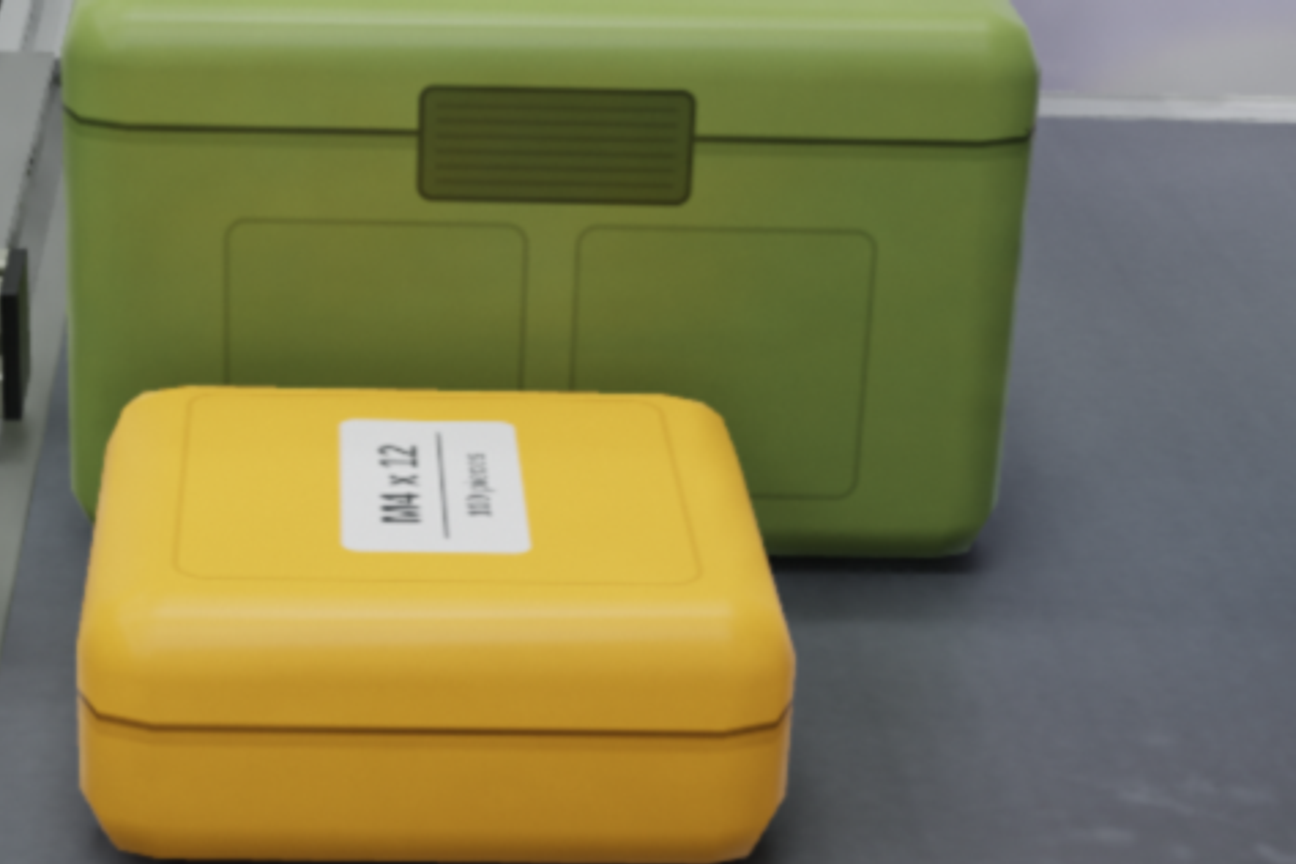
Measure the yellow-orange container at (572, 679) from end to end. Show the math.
Actual size ≈ 11.6 cm
Opposite edges: (82, 620), (787, 632)
Size in pixels = √((787 - 82)² + (632 - 620)²) = 705 px
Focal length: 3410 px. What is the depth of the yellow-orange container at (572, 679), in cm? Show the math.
Depth = focal length · actual size / size in pixels = 3410 · 11.6 / 705 = 56.1 cm
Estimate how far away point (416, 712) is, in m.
0.559
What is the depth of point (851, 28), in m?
0.651
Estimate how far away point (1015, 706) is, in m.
0.645
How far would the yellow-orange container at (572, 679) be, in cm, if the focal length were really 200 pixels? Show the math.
Depth = focal length · actual size / size in pixels = 200 · 11.6 / 705 = 3.3 cm
